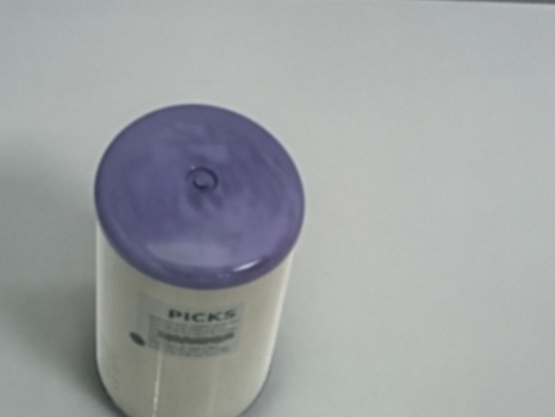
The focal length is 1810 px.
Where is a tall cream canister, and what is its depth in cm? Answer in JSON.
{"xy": [212, 344], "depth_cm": 57.5}
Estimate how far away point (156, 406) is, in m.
0.61
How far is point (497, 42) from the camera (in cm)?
72.4
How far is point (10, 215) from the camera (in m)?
0.68
